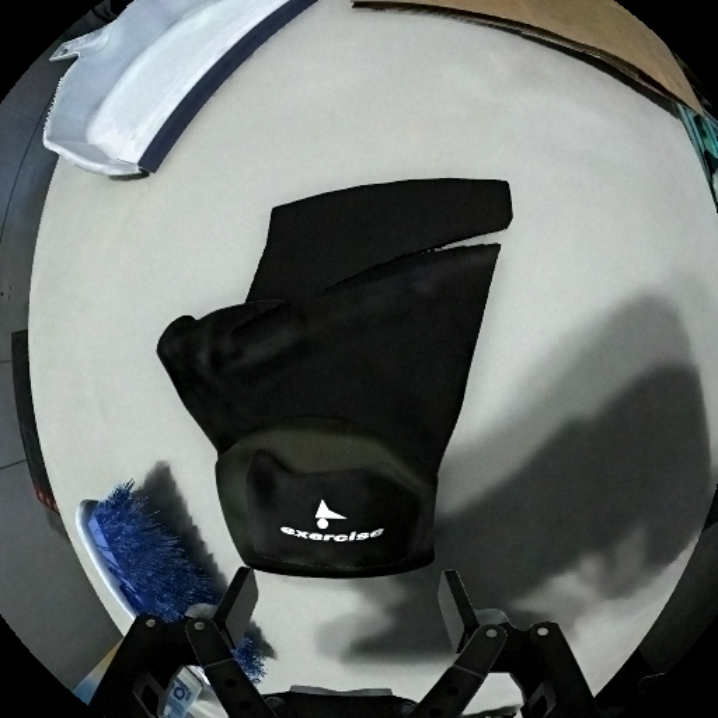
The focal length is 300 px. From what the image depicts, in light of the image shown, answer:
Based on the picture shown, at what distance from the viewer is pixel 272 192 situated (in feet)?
0.425

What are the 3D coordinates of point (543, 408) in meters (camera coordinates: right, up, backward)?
(0.085, -0.023, -0.120)

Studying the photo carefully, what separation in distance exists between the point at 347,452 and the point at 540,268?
11.6cm

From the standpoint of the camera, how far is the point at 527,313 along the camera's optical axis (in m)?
0.119

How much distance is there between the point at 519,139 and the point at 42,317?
368 mm

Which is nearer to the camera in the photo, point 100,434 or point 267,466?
point 267,466

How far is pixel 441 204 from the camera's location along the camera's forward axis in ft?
0.385

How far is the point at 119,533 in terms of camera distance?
108 millimetres

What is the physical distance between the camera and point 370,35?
0.386 ft

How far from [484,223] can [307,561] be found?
6.11 inches

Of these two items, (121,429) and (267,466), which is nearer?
(267,466)

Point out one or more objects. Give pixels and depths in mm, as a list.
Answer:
- white dustpan [133,121]: 135 mm

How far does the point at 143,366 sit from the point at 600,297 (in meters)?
0.245

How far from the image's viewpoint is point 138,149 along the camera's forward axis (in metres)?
0.126

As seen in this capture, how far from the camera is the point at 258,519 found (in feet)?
0.311

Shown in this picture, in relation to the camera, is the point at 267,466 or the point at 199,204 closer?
the point at 267,466

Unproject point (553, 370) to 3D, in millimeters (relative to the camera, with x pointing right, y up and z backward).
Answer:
(89, -5, -119)

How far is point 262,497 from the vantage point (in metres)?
0.096
